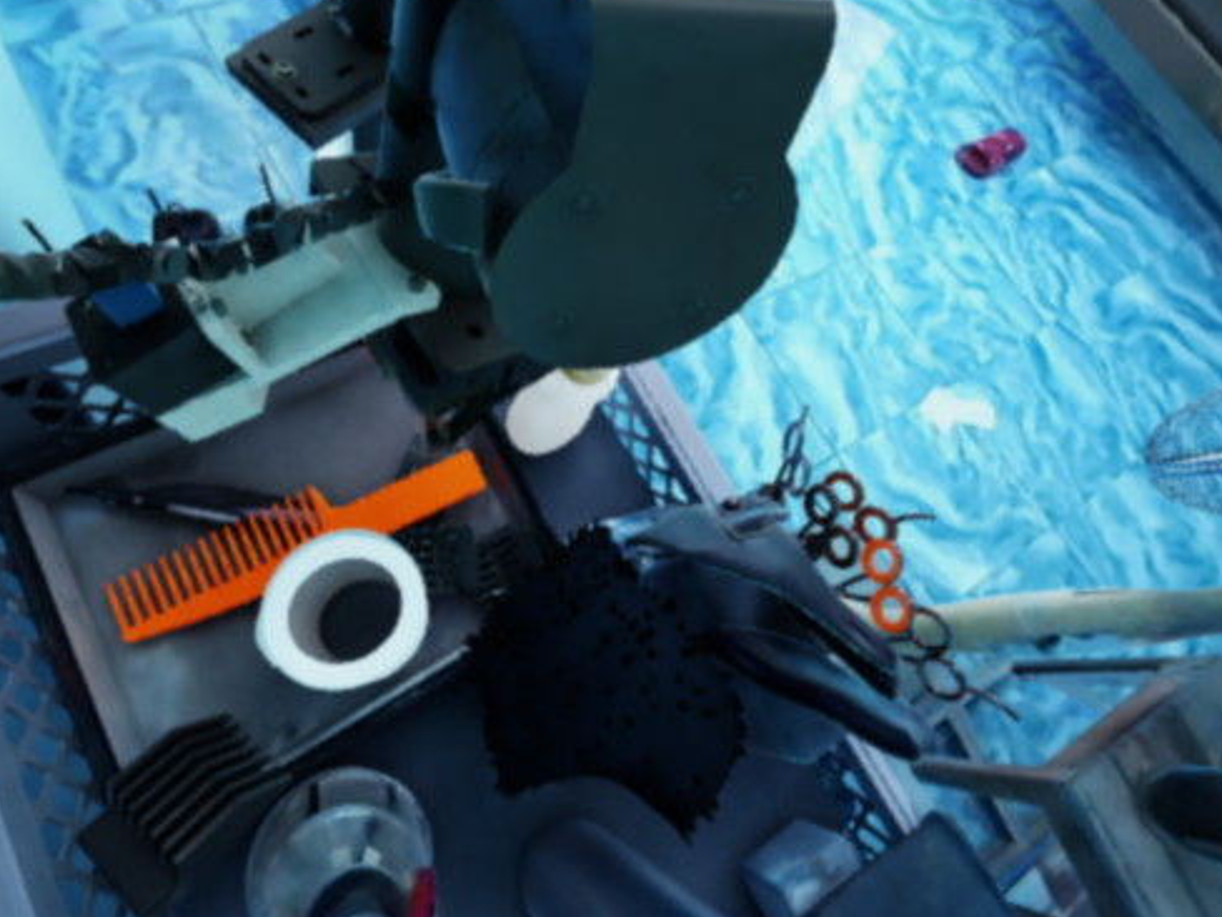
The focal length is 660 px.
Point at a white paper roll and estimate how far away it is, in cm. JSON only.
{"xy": [306, 592], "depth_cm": 30.4}
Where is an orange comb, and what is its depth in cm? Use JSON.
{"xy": [171, 617], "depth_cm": 33.6}
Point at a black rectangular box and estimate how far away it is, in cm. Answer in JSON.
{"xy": [907, 913], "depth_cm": 32.3}
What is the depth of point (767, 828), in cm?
37.8
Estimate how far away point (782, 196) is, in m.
0.11
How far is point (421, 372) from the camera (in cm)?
21.4
